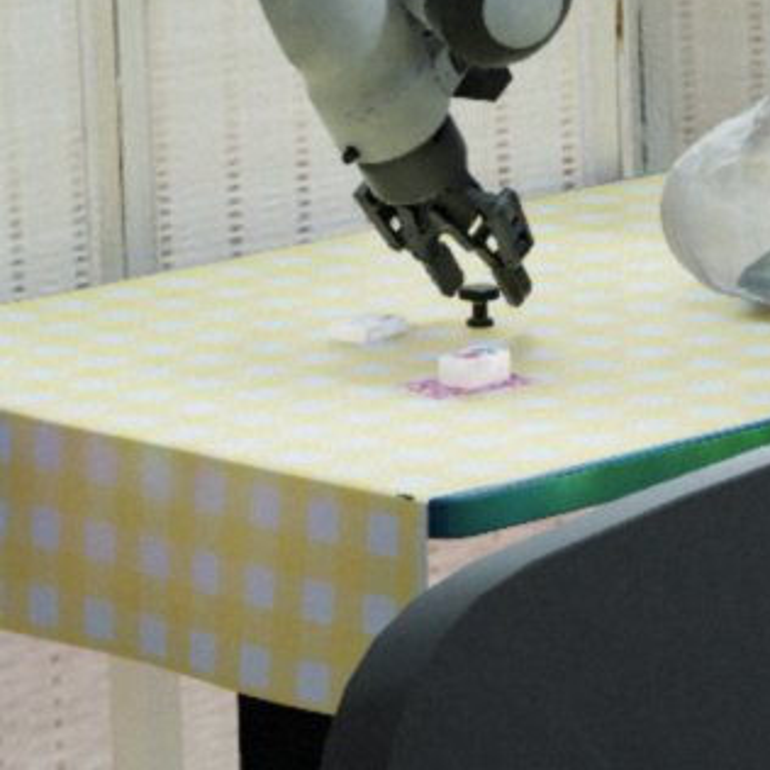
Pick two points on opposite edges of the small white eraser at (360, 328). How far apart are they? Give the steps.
True size ≈ 5.7 cm
Edge pixels: (330, 338), (404, 316)
Size in the image = √((404 - 330)² + (338 - 316)²) = 77 px
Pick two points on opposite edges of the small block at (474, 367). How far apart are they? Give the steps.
True size ≈ 4.9 cm
Edge pixels: (438, 367), (509, 367)
Size in the image = 509 - 438 = 71 px
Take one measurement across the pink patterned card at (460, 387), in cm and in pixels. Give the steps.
True size ≈ 9.7 cm
Edge pixels: (404, 391), (542, 382)
Size in the image = √((542 - 404)² + (391 - 382)²) = 138 px
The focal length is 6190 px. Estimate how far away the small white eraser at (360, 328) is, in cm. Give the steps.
Depth = focal length × true size / size in the image = 6190 × 5.7 / 77 = 458.2 cm
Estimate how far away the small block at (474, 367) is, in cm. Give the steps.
Depth = focal length × true size / size in the image = 6190 × 4.9 / 71 = 427.2 cm
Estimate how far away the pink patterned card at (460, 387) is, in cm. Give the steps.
Depth = focal length × true size / size in the image = 6190 × 9.7 / 138 = 435.1 cm
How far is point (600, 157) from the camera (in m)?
4.994
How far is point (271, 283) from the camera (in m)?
4.608
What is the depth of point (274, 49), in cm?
477.9
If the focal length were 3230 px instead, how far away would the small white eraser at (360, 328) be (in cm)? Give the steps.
Depth = focal length × true size / size in the image = 3230 × 5.7 / 77 = 239.1 cm
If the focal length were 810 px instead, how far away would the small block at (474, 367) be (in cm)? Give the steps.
Depth = focal length × true size / size in the image = 810 × 4.9 / 71 = 55.9 cm
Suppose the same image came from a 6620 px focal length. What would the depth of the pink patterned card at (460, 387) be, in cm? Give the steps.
Depth = focal length × true size / size in the image = 6620 × 9.7 / 138 = 465.3 cm
